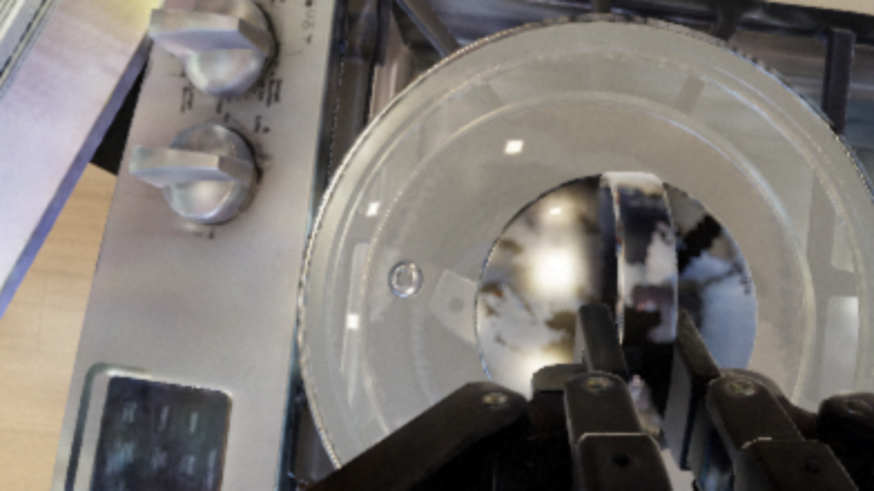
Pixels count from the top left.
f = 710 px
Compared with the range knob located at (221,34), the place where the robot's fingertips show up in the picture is lower.
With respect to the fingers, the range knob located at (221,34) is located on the left.
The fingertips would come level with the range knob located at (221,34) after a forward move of 23.3 cm.
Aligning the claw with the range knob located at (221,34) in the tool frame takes 16.9 cm left and 6.0 cm up.
